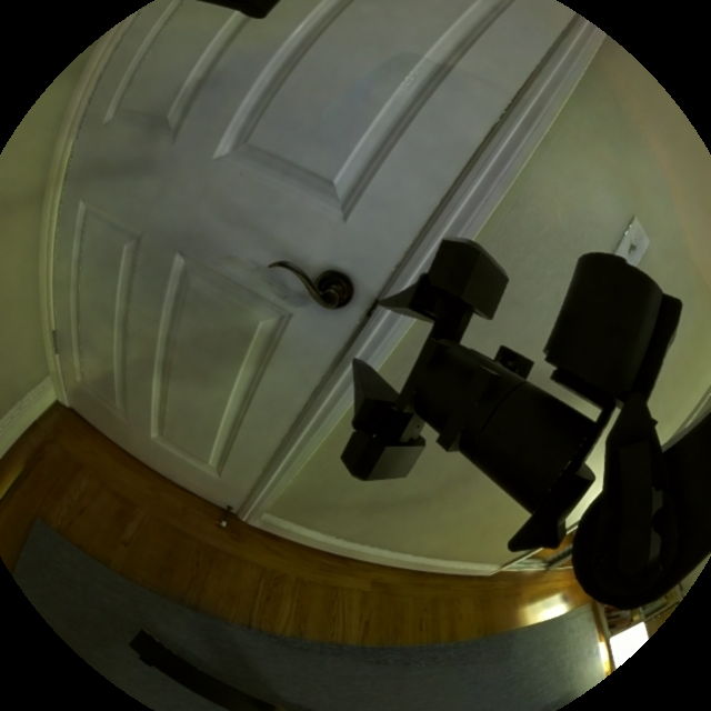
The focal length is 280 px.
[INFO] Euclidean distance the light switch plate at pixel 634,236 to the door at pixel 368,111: 55.0 centimetres.
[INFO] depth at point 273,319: 47.9 centimetres.
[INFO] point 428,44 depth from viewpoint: 22.6 centimetres.
